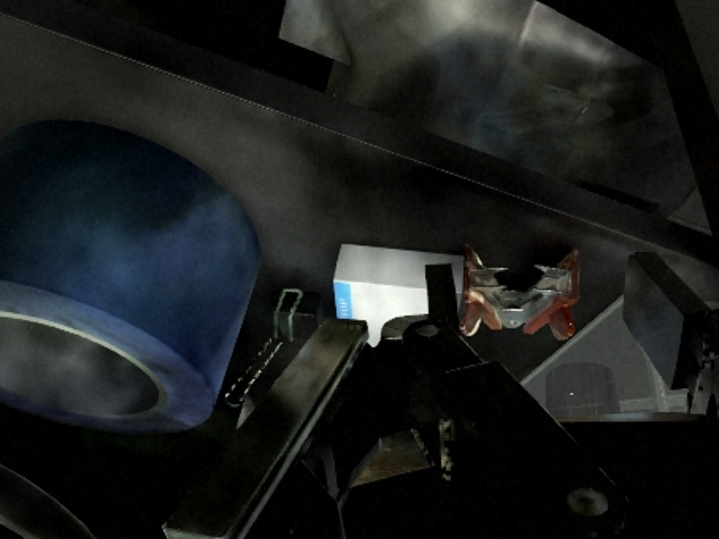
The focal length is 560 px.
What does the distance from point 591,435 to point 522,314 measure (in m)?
0.15

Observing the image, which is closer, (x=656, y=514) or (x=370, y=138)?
(x=656, y=514)

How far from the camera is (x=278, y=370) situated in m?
0.35

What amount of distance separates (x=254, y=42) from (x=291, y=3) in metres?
0.07

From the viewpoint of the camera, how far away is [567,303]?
0.21 metres

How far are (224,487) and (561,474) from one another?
0.05 metres

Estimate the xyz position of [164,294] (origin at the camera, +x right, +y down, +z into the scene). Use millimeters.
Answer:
(-64, 8, 190)

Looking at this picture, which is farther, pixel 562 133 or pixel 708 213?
pixel 562 133

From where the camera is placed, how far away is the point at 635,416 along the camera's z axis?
0.09 metres

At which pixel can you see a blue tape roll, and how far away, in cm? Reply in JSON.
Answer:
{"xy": [149, 279], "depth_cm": 18.8}

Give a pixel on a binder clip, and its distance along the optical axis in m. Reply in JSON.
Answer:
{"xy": [299, 308], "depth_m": 0.269}

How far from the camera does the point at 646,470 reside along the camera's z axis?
0.08m

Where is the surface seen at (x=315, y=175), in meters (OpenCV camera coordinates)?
(-0.016, -0.036, 0.217)

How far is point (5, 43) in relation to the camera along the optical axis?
0.20 metres

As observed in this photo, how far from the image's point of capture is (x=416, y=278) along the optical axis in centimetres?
23.1

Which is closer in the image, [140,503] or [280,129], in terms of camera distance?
[280,129]

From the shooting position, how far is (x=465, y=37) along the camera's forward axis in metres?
0.49

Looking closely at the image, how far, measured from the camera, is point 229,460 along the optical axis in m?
0.08

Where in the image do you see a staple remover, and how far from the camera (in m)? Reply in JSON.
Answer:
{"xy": [545, 303], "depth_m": 0.218}

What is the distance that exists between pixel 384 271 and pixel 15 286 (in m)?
0.13
